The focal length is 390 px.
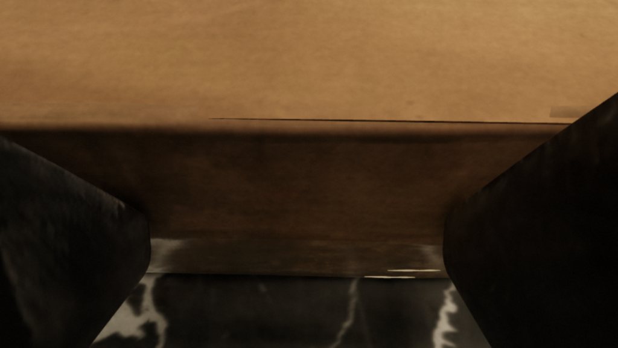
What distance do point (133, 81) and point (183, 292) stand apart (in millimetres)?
65

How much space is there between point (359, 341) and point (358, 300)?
0.036 ft

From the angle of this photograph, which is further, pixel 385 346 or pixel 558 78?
pixel 385 346

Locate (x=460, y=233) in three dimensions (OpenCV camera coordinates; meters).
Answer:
(0.031, 0.012, 0.081)

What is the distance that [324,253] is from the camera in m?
0.104

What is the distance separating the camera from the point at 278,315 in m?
0.111

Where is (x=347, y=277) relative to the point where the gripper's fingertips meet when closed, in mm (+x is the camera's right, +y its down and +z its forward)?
(14, 24, 30)

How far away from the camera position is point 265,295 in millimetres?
114

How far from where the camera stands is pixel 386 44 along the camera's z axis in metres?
0.082

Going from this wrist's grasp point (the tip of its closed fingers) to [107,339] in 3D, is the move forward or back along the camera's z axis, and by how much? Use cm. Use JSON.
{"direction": "forward", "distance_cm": 2.0}

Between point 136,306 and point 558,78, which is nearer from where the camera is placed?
point 558,78

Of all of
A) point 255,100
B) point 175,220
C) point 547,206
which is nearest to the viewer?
point 547,206

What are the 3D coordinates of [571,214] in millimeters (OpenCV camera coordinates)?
(32, 5, 48)

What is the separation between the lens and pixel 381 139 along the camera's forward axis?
0.238ft

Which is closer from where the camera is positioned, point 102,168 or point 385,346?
point 102,168

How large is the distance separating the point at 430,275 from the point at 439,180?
45mm

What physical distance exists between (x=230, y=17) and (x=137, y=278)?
0.061 meters

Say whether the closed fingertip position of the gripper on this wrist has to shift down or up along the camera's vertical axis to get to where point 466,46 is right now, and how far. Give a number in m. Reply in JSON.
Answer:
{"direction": "up", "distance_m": 0.033}

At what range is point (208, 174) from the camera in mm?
80

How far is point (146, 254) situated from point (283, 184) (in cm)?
3.7

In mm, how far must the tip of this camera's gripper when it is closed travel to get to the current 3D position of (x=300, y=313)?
42

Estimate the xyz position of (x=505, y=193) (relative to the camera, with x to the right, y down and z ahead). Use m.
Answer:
(0.032, 0.003, 0.063)

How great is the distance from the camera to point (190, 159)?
0.077 m

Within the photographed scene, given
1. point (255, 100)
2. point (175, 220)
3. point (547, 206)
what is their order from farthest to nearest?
point (175, 220), point (255, 100), point (547, 206)

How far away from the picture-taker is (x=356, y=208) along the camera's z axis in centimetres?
8.9

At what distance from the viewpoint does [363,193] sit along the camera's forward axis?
8.5cm
